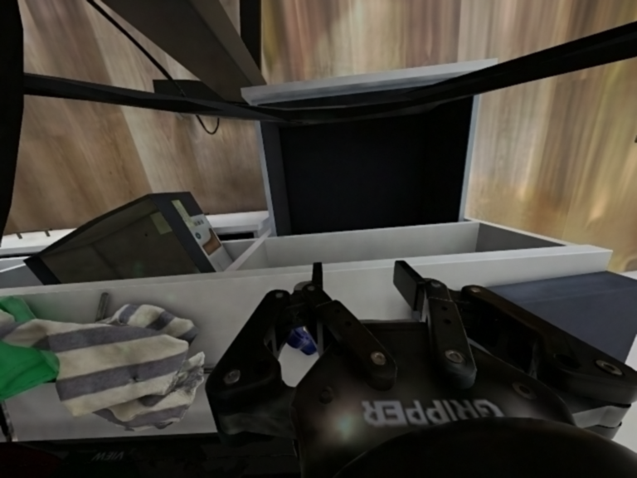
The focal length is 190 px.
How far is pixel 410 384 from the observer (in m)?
0.062

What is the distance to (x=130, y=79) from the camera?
28.09 inches

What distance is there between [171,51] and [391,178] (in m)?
0.605

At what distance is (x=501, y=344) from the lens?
93mm

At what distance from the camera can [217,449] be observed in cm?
29.4

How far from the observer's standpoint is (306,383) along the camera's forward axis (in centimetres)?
6.3

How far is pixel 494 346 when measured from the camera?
0.098 m

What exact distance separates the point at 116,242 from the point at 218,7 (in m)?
0.532

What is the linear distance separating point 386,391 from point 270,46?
3.191 feet

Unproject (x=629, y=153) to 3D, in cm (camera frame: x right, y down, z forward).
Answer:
(123.9, -34.2, 76.7)

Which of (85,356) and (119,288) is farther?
(119,288)

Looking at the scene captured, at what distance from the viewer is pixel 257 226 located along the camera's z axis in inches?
19.37

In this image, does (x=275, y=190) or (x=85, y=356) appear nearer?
(x=85, y=356)

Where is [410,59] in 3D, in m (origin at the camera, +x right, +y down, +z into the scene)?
(0.326, -0.639, 0.686)

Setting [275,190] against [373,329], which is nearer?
[373,329]

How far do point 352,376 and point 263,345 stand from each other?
0.114 feet

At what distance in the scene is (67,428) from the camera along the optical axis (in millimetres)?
373
